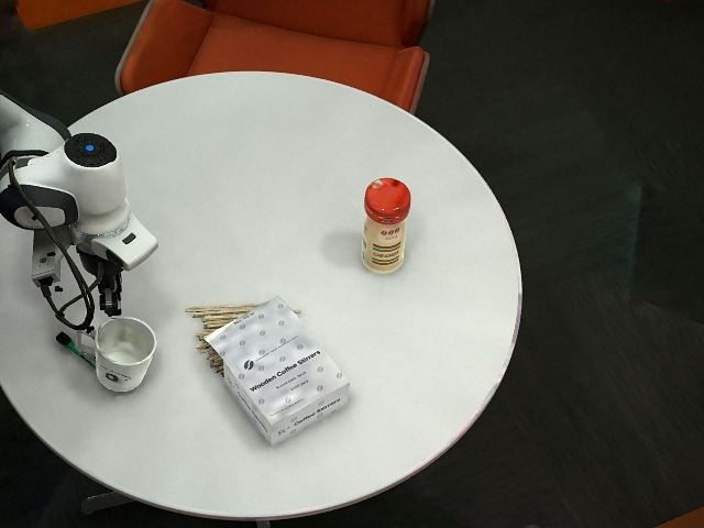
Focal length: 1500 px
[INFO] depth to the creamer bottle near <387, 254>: 2.49m
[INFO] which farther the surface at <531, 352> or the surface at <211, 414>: the surface at <531, 352>
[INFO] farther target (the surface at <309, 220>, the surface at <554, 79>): the surface at <554, 79>
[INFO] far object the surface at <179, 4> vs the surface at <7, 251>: the surface at <179, 4>
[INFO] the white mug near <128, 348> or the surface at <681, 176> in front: the white mug near <128, 348>
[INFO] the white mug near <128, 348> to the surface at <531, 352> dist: 1.23m
